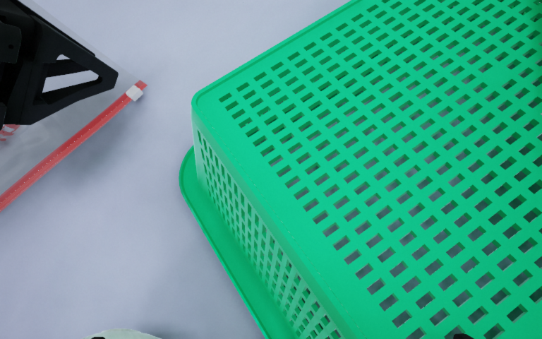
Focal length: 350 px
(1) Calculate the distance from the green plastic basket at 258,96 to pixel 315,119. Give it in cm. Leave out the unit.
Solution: 3.5
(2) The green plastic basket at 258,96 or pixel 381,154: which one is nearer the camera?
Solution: pixel 381,154
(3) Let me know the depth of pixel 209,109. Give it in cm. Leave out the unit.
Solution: 19.3
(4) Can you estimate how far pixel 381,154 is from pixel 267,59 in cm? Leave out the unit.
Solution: 8.7
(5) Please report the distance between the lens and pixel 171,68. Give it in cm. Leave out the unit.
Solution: 34.6
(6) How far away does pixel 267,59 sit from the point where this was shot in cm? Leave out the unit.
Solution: 20.4
